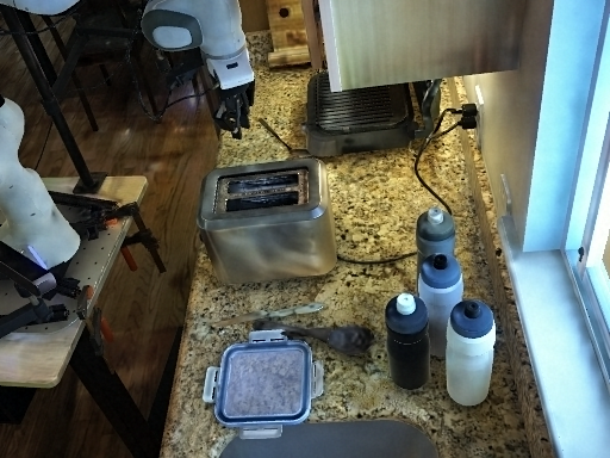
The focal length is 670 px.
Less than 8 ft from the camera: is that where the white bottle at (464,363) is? yes
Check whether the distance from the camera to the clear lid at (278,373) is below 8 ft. yes
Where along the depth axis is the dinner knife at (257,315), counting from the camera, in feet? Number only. 4.5
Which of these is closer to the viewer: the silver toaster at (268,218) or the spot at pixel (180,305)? silver toaster at (268,218)
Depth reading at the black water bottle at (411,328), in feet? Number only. 3.5
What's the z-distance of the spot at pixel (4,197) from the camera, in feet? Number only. 4.8
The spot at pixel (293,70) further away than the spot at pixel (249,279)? yes
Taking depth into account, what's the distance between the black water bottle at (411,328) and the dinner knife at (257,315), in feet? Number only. 1.3
